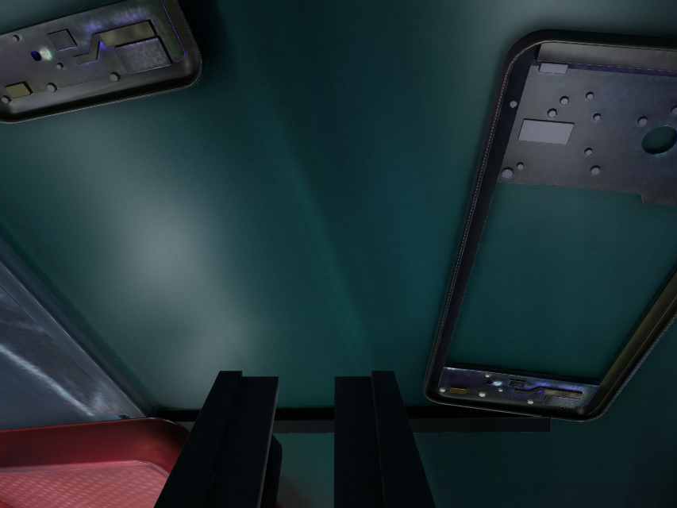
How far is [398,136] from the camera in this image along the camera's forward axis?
16.3 cm

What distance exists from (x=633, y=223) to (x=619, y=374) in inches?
3.18

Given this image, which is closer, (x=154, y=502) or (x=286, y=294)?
(x=286, y=294)

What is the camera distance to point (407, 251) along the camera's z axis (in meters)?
0.20

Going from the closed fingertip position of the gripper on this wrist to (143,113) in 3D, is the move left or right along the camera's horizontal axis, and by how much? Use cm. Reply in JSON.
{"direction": "left", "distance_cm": 5.5}

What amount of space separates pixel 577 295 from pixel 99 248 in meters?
0.19

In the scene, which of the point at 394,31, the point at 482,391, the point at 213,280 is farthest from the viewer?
the point at 482,391

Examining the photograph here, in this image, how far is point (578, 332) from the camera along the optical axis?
0.703ft

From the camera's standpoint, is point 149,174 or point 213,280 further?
point 213,280

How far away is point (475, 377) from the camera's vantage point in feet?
0.78

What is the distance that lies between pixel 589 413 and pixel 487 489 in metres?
0.11

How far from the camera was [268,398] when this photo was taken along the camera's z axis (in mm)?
103

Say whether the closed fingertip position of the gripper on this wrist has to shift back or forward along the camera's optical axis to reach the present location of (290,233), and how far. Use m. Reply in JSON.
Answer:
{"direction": "forward", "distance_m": 0.085}

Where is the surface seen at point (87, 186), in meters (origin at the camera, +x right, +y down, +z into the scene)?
(-0.091, -0.024, 0.194)

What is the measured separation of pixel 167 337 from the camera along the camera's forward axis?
0.838 feet

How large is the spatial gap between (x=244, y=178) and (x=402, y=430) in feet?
0.37

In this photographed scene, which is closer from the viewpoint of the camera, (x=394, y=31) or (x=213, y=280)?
(x=394, y=31)

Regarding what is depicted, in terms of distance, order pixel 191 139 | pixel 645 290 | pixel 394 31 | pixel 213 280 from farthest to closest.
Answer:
pixel 213 280
pixel 645 290
pixel 191 139
pixel 394 31

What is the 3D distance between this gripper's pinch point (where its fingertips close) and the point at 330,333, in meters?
0.12

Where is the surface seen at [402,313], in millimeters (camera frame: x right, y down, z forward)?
(26, 24, 220)

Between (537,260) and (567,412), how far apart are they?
0.10m

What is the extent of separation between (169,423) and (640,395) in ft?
0.78

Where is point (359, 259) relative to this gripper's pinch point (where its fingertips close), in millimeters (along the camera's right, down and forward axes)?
(14, -33, 90)

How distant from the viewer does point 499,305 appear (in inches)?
8.25

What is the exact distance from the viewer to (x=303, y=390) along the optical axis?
10.73 inches

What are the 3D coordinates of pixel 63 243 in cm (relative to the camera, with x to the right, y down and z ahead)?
(-11.2, -0.4, 21.8)

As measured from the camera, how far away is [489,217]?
7.08 inches
